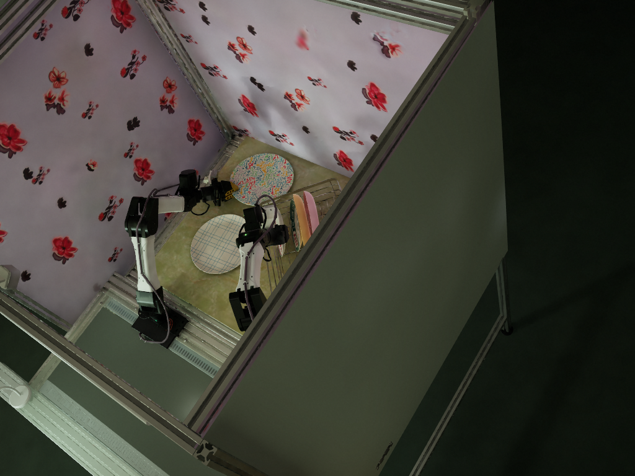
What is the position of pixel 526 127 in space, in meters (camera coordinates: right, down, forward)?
(1.031, -0.547, 3.288)

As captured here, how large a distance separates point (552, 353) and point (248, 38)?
173.6cm

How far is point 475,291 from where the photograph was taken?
6.859ft

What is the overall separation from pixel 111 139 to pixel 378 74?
1014mm

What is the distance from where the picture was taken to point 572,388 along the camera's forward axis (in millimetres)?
2636

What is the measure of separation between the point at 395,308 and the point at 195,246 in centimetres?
115.5

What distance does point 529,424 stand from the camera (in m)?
2.614

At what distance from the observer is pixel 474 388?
2739mm

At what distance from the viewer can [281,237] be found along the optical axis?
2.129 meters

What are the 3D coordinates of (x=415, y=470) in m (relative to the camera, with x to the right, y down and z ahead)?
(0.361, 0.861, 2.461)

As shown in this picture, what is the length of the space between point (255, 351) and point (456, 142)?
2.178ft

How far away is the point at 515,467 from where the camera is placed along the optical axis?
8.373 feet

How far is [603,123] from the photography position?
3182mm

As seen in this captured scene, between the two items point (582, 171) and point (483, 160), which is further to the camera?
point (582, 171)

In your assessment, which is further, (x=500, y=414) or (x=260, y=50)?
(x=500, y=414)

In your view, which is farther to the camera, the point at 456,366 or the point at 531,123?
the point at 531,123

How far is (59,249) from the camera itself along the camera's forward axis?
7.547 feet
